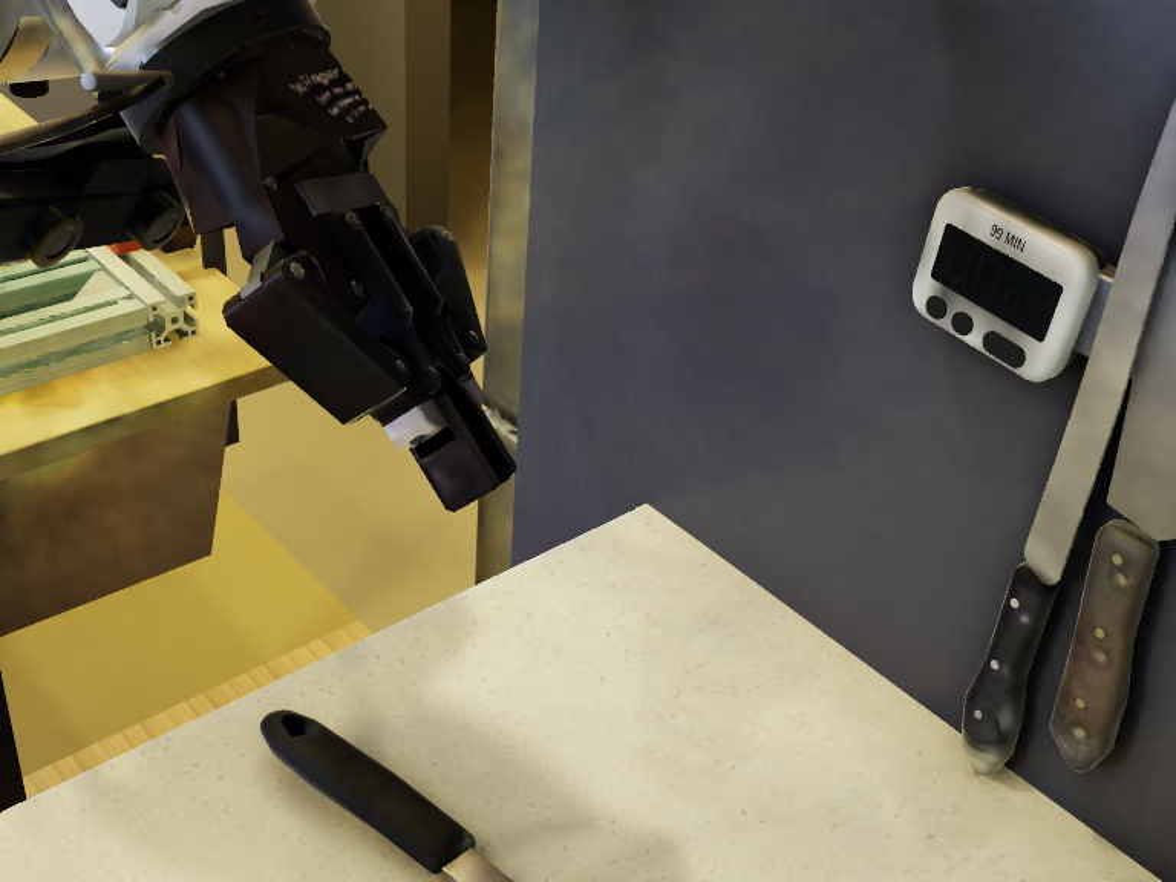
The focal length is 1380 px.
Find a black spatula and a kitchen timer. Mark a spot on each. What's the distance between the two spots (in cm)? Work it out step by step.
Black spatula: at (382, 786), depth ≈ 64.8 cm
Kitchen timer: at (994, 258), depth ≈ 59.1 cm
Difference across the image ≈ 36.1 cm
Depth difference = 64.8 - 59.1 = 5.7 cm
Total distance = √(difference across the image² + depth difference²) = √(36.1² + 5.7²) = 36.5 cm
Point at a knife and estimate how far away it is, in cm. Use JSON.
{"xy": [1153, 212], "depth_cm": 53.3}
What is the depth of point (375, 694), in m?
0.72
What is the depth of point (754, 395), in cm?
77.1
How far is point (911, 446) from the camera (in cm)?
69.2
